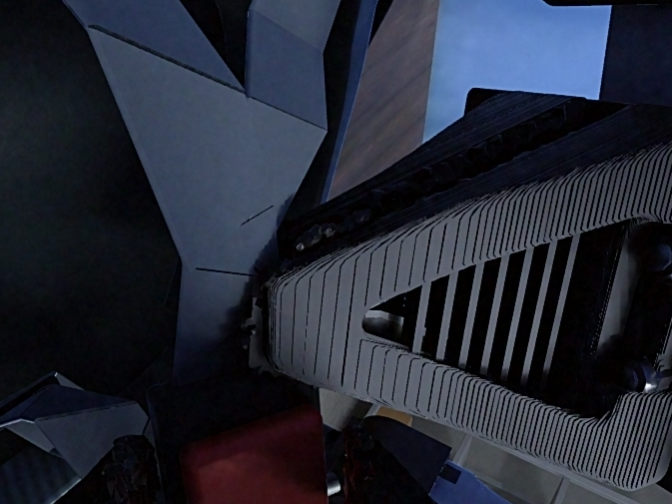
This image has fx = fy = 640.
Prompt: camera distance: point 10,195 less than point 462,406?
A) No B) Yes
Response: A)

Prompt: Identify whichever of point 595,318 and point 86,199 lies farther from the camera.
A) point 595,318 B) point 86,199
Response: B)

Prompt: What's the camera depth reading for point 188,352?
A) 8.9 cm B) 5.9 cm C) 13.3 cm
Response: A)

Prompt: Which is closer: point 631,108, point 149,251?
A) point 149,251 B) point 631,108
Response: B)

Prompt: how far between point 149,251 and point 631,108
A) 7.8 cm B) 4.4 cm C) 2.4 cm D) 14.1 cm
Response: D)

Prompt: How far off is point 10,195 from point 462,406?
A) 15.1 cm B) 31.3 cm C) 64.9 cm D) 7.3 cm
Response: A)

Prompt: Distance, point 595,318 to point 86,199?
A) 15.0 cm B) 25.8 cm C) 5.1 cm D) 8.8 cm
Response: A)

